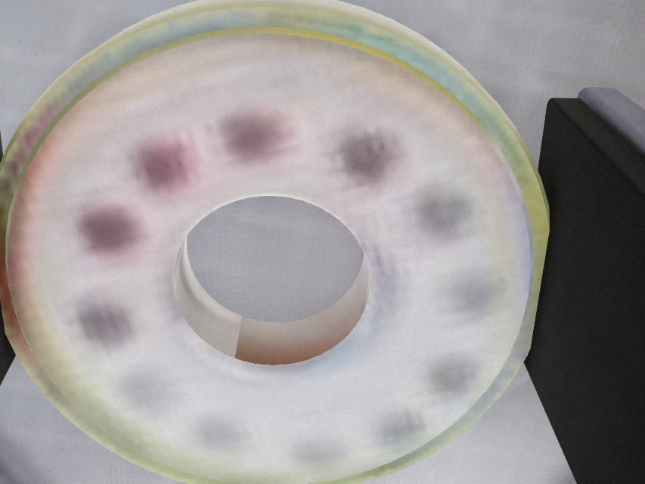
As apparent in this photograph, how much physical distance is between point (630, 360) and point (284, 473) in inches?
1.78

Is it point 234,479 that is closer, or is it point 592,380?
point 592,380

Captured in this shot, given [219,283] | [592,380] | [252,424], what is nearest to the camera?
[592,380]

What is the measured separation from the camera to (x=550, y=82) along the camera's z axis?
0.142m

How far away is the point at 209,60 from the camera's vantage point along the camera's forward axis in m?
0.078

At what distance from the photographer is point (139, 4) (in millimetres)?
134

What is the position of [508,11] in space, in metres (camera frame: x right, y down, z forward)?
(0.028, -0.035, 0.137)

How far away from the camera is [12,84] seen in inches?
5.45

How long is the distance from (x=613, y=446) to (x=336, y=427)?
3.4cm

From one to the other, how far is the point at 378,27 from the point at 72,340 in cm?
4.3

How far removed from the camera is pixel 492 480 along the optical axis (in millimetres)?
176

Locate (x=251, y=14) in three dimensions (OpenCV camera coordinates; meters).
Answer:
(-0.006, -0.020, 0.078)

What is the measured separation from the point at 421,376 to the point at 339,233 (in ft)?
0.197

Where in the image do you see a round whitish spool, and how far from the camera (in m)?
[167,377], 0.093 m

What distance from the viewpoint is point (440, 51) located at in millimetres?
83

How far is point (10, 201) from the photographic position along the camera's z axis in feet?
0.277

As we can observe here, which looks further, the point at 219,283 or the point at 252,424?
the point at 219,283

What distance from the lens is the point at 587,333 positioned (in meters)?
0.077
